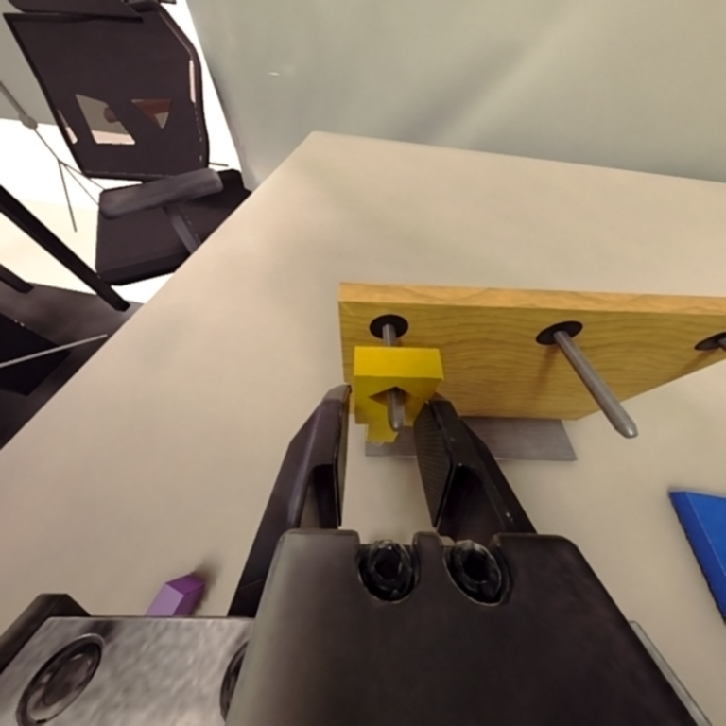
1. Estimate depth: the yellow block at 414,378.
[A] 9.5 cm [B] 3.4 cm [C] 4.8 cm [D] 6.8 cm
D
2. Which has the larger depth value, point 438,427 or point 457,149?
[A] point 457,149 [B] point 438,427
A
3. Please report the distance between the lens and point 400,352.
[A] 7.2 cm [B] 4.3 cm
A
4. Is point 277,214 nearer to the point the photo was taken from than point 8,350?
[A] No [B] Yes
B
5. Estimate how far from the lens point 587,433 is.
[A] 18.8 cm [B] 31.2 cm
A
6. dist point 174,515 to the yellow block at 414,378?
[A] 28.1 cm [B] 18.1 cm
B
